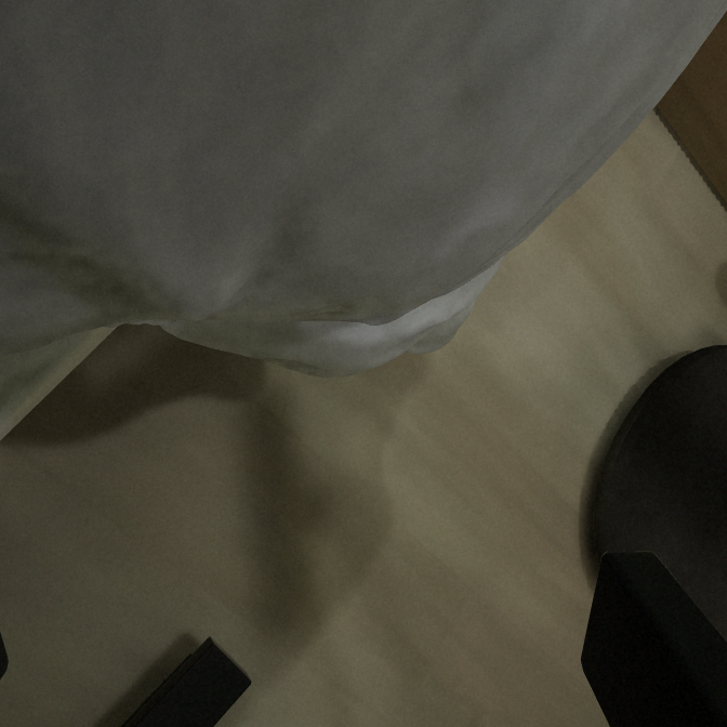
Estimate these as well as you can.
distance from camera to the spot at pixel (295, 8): 5 centimetres
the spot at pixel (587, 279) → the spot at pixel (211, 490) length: 80 centimetres
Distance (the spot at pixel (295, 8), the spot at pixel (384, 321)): 18 centimetres
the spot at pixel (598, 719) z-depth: 90 centimetres
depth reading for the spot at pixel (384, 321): 23 centimetres
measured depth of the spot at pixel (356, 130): 8 centimetres
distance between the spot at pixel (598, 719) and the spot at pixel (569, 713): 7 centimetres
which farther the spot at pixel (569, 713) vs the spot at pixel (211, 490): the spot at pixel (569, 713)
